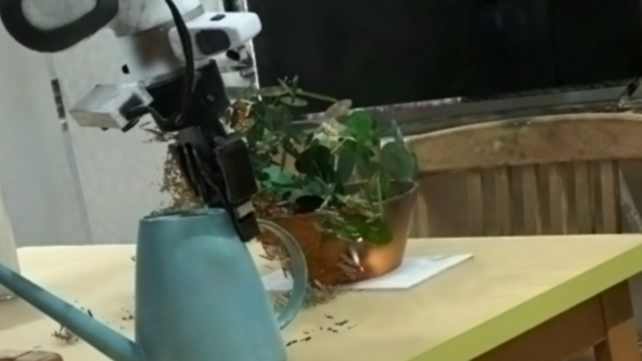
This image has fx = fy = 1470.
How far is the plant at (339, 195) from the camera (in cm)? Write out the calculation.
True size ≈ 25.5 cm
Edge pixels: (292, 84), (374, 278)
Size in the image = √((374 − 292)² + (278 − 84)²) = 211 px
Depth = focal length × true size ÷ size in the image = 1470 × 25.5 ÷ 211 = 177.7 cm
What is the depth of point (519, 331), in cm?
152.0
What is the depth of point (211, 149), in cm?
139.6
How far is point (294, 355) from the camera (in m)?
1.495
